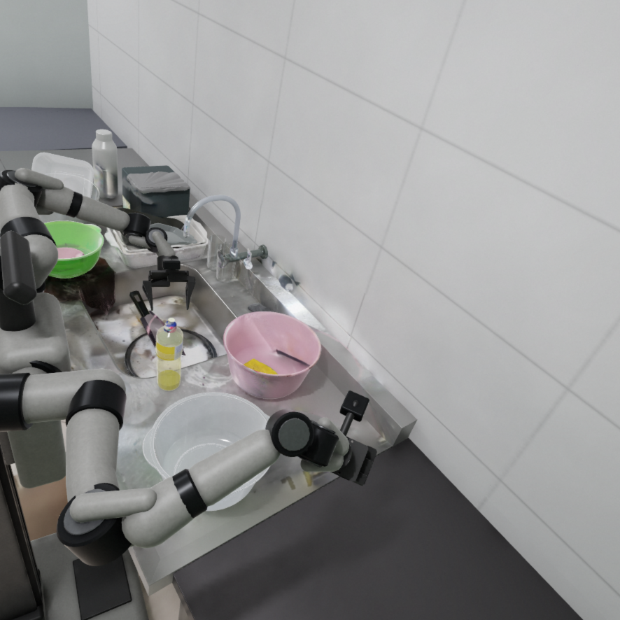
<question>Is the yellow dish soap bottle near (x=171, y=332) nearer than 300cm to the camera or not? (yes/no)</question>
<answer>yes</answer>
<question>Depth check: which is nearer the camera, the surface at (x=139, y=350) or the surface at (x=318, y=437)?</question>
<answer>the surface at (x=318, y=437)</answer>
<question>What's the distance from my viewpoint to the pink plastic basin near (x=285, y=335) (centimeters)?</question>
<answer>151.2cm</answer>
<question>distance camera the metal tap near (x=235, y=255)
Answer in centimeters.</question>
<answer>167.0cm</answer>
